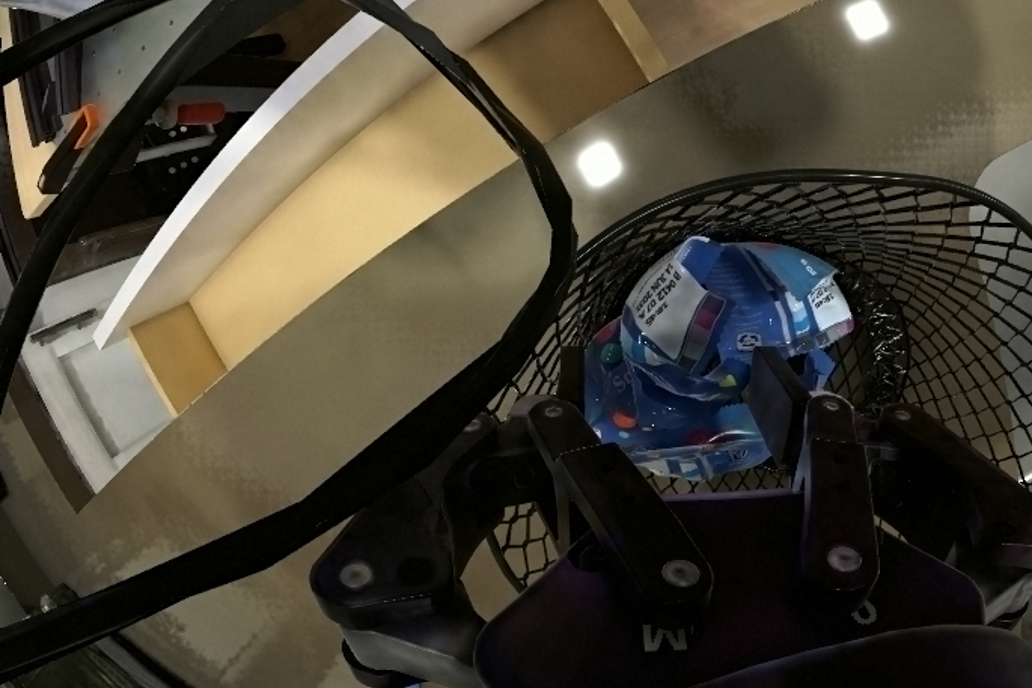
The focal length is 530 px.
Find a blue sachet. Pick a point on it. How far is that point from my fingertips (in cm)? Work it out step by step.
Where the fingertips would meet: at (666, 369), depth ≈ 16.8 cm
Blue sachet: at (687, 324), depth ≈ 14.6 cm
Ahead = object depth - fingertip depth = 14.6 - 16.8 = -2.2 cm
Right of the fingertips ≈ 0.2 cm
Down from the fingertips ≈ -1.4 cm
Straight-line distance = √(ahead² + right² + down²) = √((-2.2)² + 0.2² + (-1.4)²) = 2.6 cm
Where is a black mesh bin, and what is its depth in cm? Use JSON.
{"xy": [597, 247], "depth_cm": 11.9}
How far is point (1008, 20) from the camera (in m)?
0.157
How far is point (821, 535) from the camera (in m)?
0.074
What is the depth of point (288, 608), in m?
0.383
